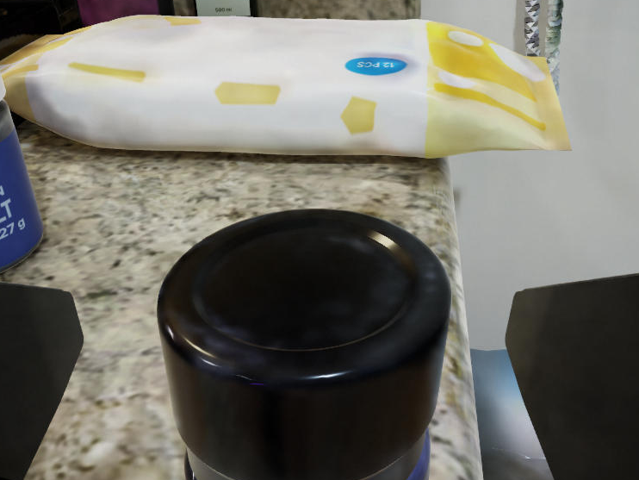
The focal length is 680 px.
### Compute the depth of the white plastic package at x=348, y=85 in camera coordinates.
14.3 inches.

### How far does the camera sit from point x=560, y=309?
3.7 inches.

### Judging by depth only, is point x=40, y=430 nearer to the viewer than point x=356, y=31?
Yes.

